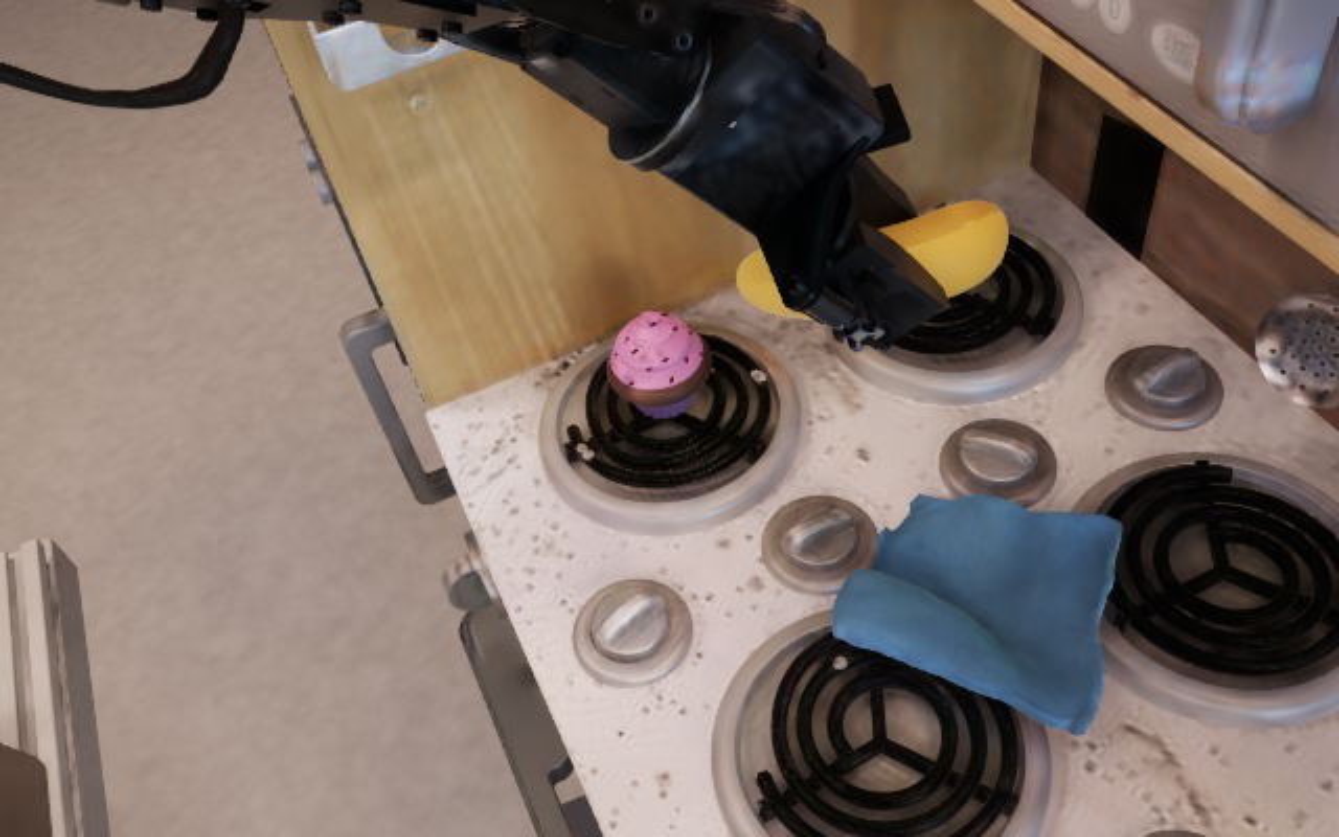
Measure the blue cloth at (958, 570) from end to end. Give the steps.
Real size: about 10.6 cm
Opposite edges: (878, 537), (1098, 629)
Apparent size = sqrt((1098 - 878)^2 + (629 - 537)^2) = 238 px
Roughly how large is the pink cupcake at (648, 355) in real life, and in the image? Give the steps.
Real size: about 4.6 cm
Opposite edges: (619, 334), (696, 391)
Apparent size = sqrt((696 - 619)^2 + (391 - 334)^2) = 96 px
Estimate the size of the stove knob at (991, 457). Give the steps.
Real size: about 3.6 cm
Opposite edges: (958, 457), (1037, 457)
Apparent size = 1037 - 958 = 79 px
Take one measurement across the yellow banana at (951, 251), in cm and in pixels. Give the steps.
Real size: about 2.6 cm
Opposite edges: (937, 209), (965, 290)
Apparent size = sqrt((965 - 937)^2 + (290 - 209)^2) = 86 px
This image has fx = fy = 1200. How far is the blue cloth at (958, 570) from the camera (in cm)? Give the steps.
Depth = focal length * real size / apparent size = 1200 * 10.6 / 238 = 53.4 cm
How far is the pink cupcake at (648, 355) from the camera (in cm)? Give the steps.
Depth = focal length * real size / apparent size = 1200 * 4.6 / 96 = 57.5 cm
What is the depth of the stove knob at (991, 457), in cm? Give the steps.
Depth = focal length * real size / apparent size = 1200 * 3.6 / 79 = 54.7 cm
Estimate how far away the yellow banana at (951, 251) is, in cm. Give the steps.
Depth = focal length * real size / apparent size = 1200 * 2.6 / 86 = 36.3 cm
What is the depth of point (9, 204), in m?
1.912
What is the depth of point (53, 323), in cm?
169.9
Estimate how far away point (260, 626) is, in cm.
130.7
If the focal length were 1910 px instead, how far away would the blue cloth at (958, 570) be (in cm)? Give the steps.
Depth = focal length * real size / apparent size = 1910 * 10.6 / 238 = 85.1 cm
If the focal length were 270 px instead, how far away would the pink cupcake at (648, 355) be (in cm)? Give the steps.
Depth = focal length * real size / apparent size = 270 * 4.6 / 96 = 12.9 cm
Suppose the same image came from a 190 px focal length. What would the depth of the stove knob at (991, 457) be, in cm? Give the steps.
Depth = focal length * real size / apparent size = 190 * 3.6 / 79 = 8.7 cm
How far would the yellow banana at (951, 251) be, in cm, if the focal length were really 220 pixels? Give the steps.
Depth = focal length * real size / apparent size = 220 * 2.6 / 86 = 6.7 cm
